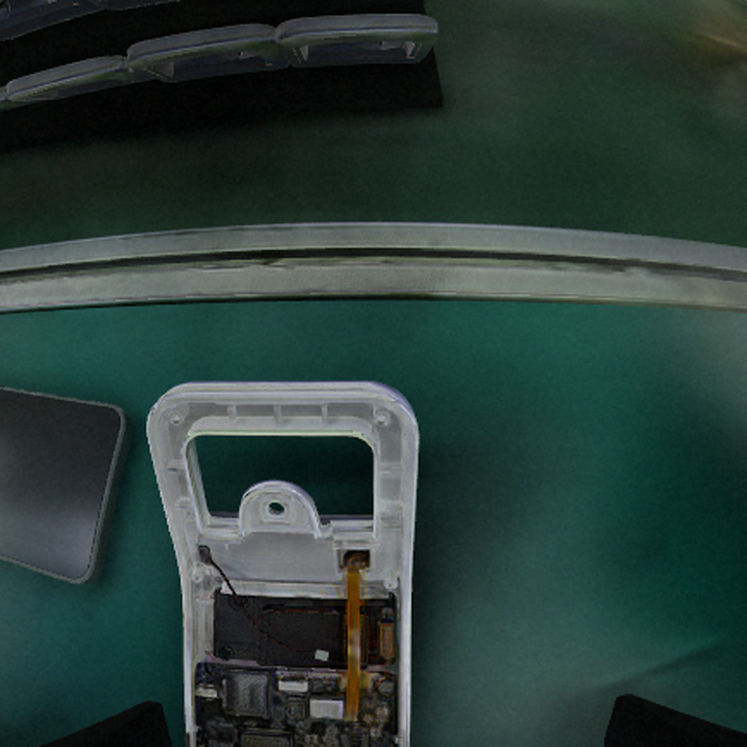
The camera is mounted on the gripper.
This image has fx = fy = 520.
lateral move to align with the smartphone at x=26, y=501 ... 14.1 centimetres to the left
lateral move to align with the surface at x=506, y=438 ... 4.8 centimetres to the right
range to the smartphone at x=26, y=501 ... 17.2 centimetres
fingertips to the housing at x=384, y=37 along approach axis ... 13.8 centimetres
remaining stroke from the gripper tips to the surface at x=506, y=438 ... 11.4 centimetres
